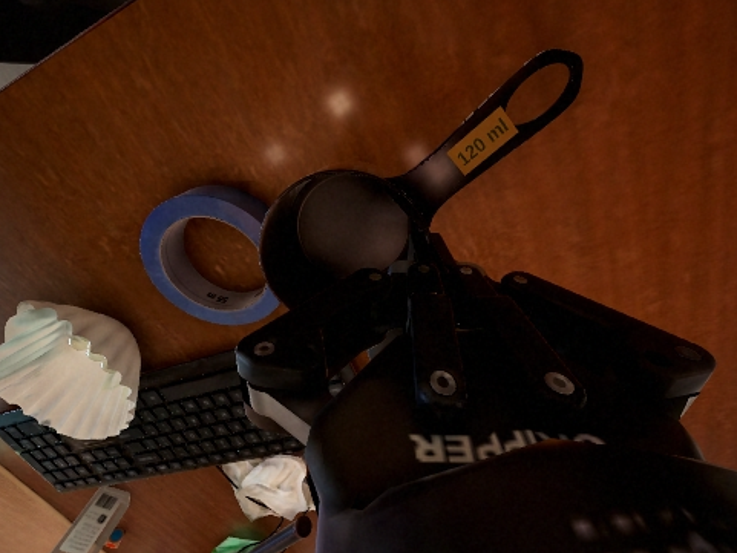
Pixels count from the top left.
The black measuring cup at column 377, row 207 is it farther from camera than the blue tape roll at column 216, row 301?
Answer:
No
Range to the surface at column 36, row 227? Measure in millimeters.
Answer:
277 mm
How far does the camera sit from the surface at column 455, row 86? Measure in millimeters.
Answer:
203 mm
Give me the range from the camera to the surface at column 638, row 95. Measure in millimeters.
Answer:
198 mm
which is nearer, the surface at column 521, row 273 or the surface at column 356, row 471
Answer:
The surface at column 356, row 471
